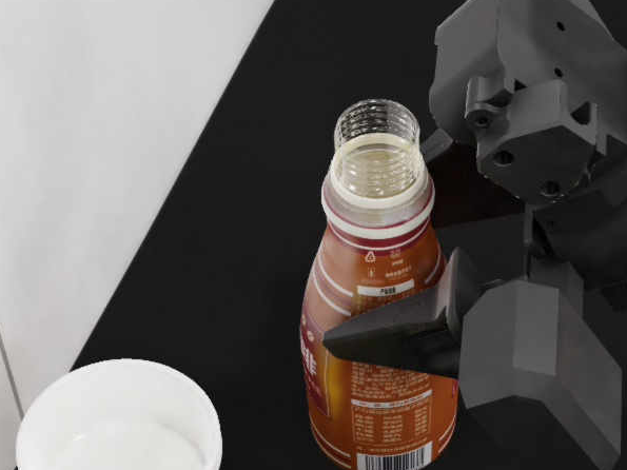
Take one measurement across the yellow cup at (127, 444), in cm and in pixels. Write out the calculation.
True size: about 7.4 cm
Edge pixels: (15, 444), (219, 444)
Size in pixels = 219 - 15 = 204 px
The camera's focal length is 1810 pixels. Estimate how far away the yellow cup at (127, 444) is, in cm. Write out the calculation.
Distance = focal length * true size / size in pixels = 1810 * 7.4 / 204 = 65.7 cm
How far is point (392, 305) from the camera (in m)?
0.601
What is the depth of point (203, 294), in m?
0.805
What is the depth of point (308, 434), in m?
0.761
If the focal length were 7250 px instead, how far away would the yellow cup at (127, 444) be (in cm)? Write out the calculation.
Distance = focal length * true size / size in pixels = 7250 * 7.4 / 204 = 263.0 cm
